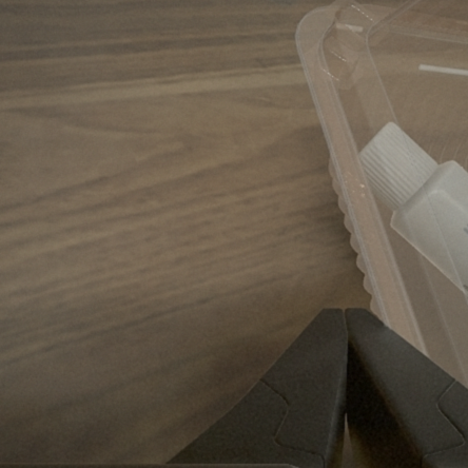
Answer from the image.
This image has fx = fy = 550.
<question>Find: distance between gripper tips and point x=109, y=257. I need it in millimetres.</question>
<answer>approx. 80 mm</answer>
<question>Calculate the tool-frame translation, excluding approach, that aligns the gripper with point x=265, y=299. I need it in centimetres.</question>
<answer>left 2.0 cm, then down 2.1 cm</answer>
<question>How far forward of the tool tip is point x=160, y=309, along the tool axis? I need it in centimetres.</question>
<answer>approx. 4.2 cm</answer>
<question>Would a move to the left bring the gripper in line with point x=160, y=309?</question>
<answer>yes</answer>
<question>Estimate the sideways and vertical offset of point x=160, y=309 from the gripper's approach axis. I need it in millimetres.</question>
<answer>left 48 mm, then down 17 mm</answer>
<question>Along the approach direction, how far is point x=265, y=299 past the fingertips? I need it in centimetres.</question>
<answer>approx. 5.5 cm</answer>
